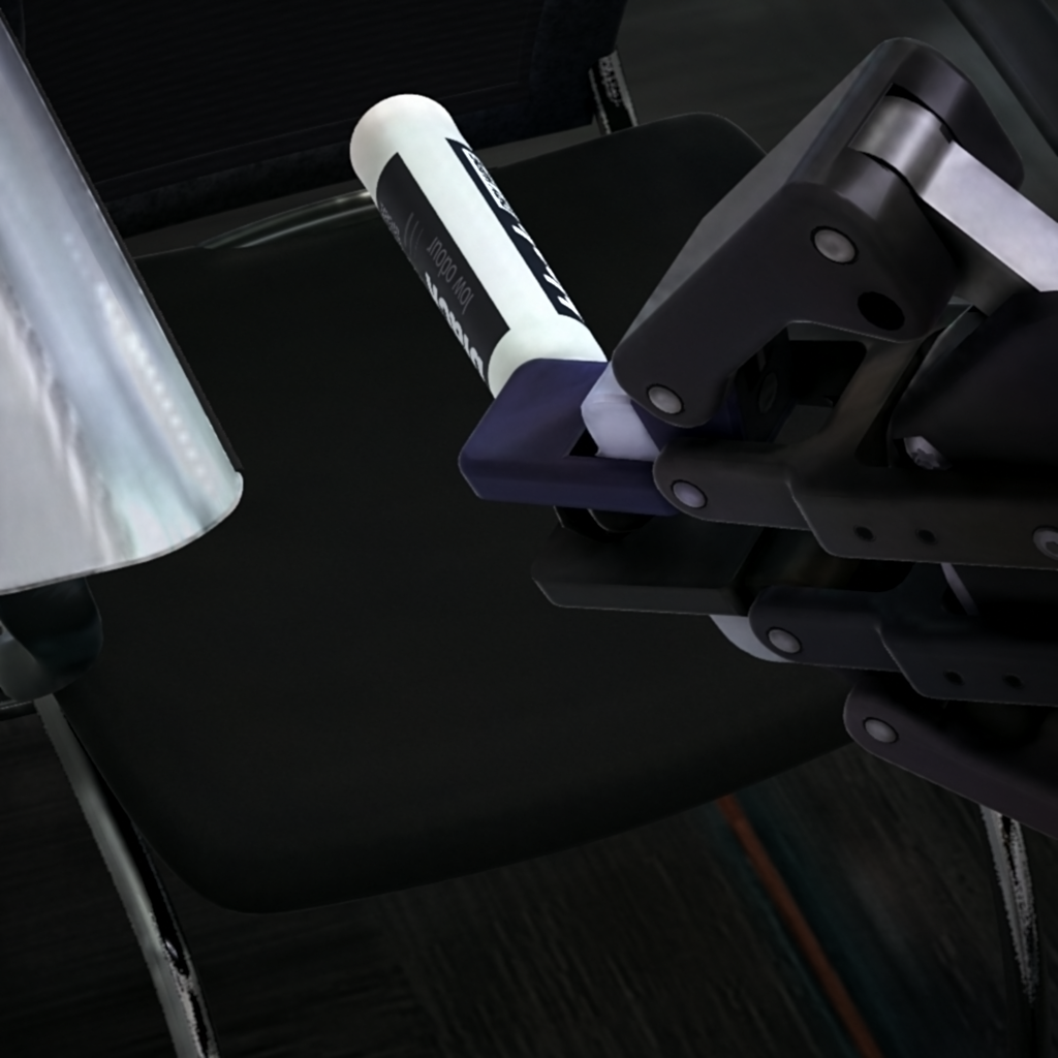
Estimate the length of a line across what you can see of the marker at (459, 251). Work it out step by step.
Real size ≈ 1.8 cm
Endpoints: (420, 276), (516, 217)
Size in the image = sqrt((516 - 420)^2 + (276 - 217)^2) = 113 px
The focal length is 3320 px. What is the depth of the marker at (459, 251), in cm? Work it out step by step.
Depth = focal length * real size / size in the image = 3320 * 1.8 / 113 = 52.9 cm
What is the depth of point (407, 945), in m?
1.876
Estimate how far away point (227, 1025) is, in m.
1.826
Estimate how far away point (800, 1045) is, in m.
1.845
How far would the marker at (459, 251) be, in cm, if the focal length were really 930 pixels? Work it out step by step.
Depth = focal length * real size / size in the image = 930 * 1.8 / 113 = 14.8 cm
